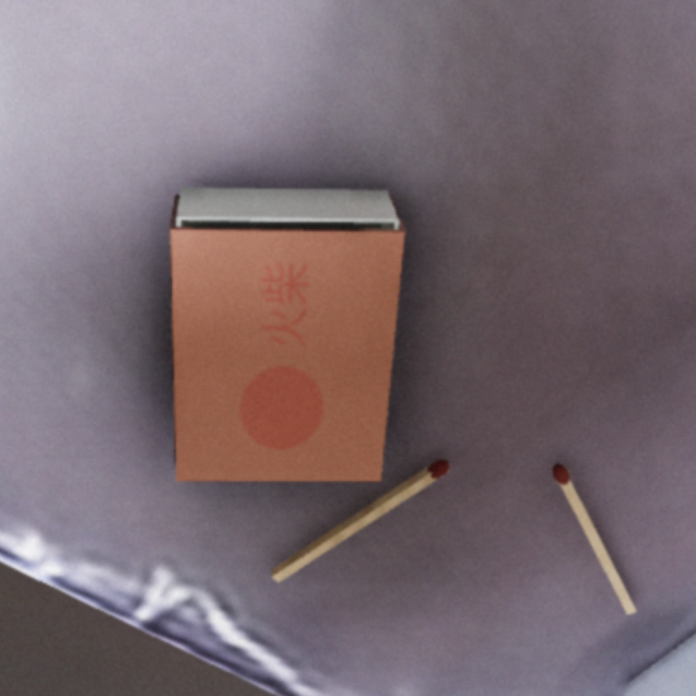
please estimate depth for the orange brown matchbox near (317, 332)
[A] 28.1 centimetres [B] 14.4 centimetres [C] 7.4 centimetres
Answer: [B]
Straight-line distance, the wooden match near (332, 541) to the orange brown matchbox near (317, 332)?
[A] 3.0 centimetres [B] 5.5 centimetres
Answer: [B]
For point (310, 445) and the wooden match near (332, 541), which is farther from the camera?
[A] point (310, 445) [B] the wooden match near (332, 541)
Answer: [B]
How far away from the viewer does point (208, 343) sit?
[A] 31.1 centimetres [B] 67.8 centimetres [C] 14.3 centimetres
Answer: [C]
What's the spatial distance between point (343, 321) and point (208, 343)?
Answer: 2.1 centimetres.
Checking: how far is point (315, 267) from my camera right now?
[A] 28.8 centimetres [B] 13.8 centimetres [C] 6.6 centimetres [D] 60.2 centimetres
Answer: [B]
depth check: point (184, 474) beyond point (234, 236)?
[A] Yes [B] No
Answer: [A]
Point (184, 474) and point (297, 367): distance?
[A] 2.8 centimetres [B] 1.2 centimetres [C] 1.8 centimetres
Answer: [A]
